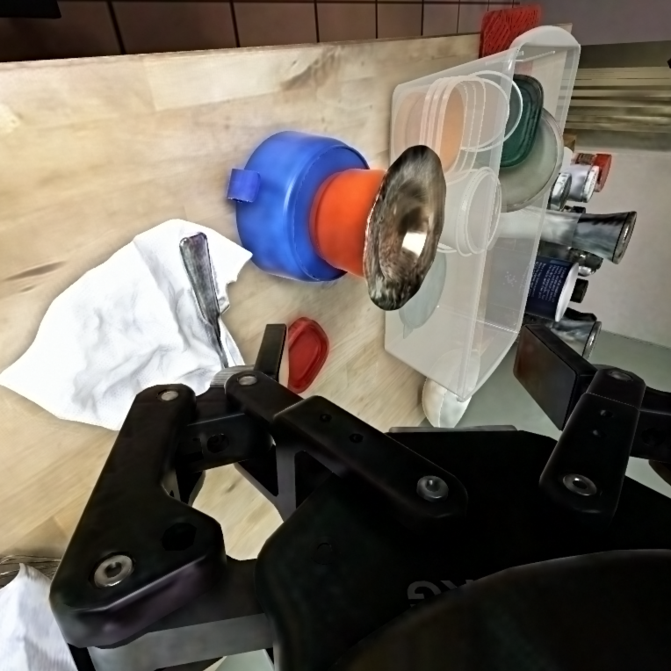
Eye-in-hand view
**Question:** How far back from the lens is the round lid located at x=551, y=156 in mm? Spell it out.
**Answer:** four hundred seventy millimetres

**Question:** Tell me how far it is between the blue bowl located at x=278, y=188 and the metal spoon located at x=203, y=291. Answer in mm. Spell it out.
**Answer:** eighty-three millimetres

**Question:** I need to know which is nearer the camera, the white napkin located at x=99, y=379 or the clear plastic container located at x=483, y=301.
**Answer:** the white napkin

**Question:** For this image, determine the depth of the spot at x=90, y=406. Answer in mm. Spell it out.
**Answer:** two hundred forty-two millimetres

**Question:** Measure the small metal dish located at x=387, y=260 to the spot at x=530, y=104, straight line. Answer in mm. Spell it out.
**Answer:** two hundred ninety-five millimetres

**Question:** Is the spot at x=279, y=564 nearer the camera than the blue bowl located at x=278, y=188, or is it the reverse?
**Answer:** the spot at x=279, y=564

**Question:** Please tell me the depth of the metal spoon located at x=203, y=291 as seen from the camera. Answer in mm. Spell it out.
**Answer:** two hundred eighty-nine millimetres

